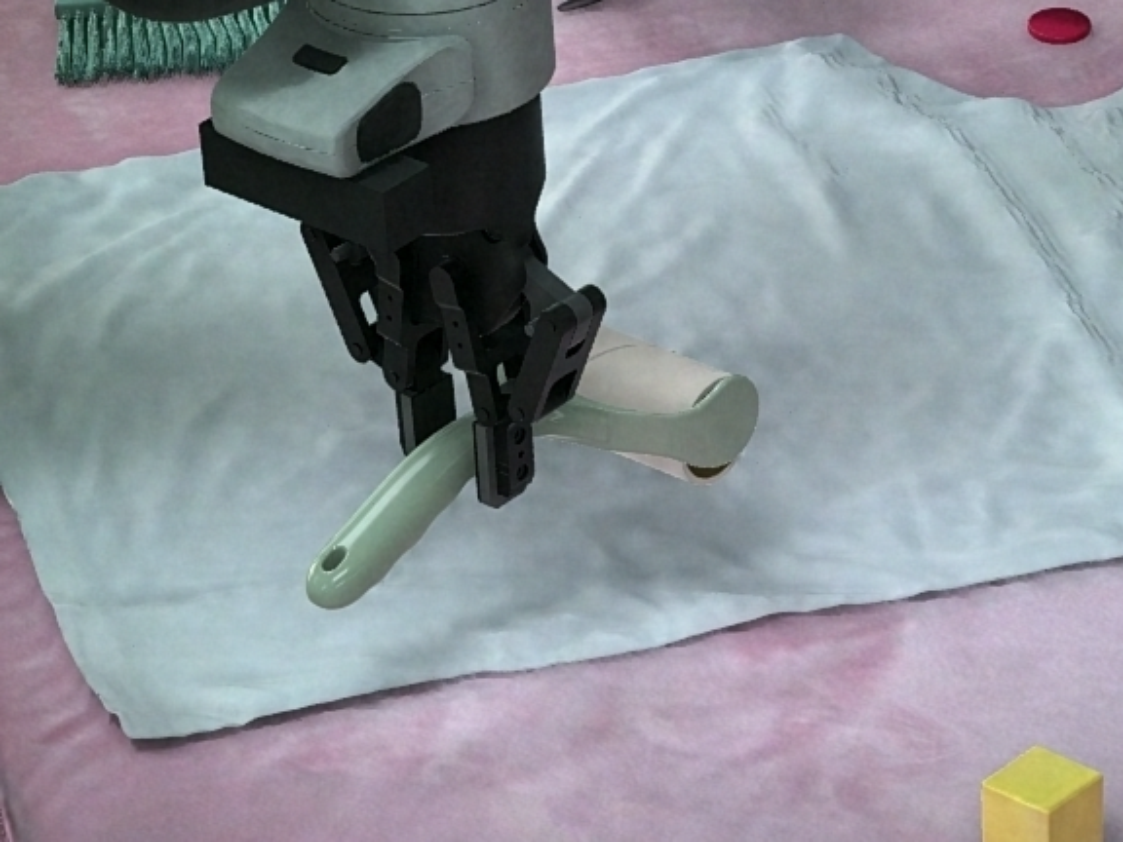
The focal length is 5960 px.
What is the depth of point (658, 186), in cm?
258.9
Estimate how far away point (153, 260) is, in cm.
254.0
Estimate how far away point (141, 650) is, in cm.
227.7
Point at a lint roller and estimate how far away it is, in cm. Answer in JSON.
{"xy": [373, 542], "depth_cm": 220.6}
